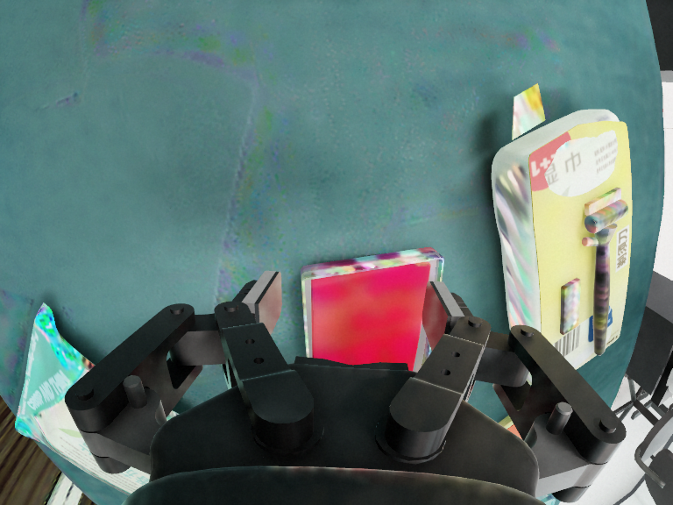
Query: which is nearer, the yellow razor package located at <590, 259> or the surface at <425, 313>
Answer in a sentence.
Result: It looks like the surface at <425, 313> is nearer.
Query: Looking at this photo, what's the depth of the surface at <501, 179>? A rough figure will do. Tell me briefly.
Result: 17 cm.
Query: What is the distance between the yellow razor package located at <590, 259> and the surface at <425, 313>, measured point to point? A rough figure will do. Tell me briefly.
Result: Close to 13 cm.
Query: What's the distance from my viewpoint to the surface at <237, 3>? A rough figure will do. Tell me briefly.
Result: About 14 cm.
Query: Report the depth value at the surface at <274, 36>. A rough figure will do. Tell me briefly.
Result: 15 cm or so.
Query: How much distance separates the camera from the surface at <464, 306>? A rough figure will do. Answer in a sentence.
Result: I'd say 13 cm.
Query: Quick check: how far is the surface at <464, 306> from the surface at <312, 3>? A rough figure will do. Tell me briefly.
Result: Best guess: 17 cm.
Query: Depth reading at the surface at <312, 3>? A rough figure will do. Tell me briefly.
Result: Roughly 15 cm from the viewpoint.
